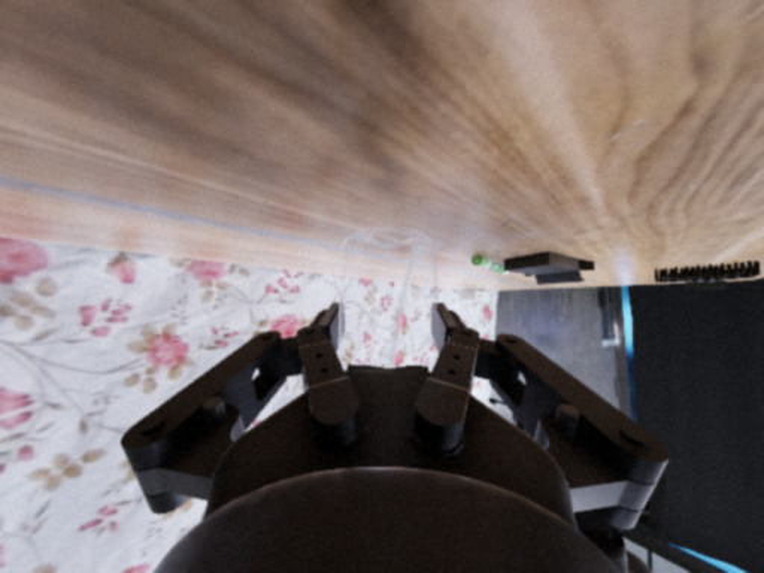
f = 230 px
gripper advance to level with the black rectangular container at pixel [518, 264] ... 21.8 centimetres.
sideways move to the black rectangular container ... Right: 20.4 centimetres.
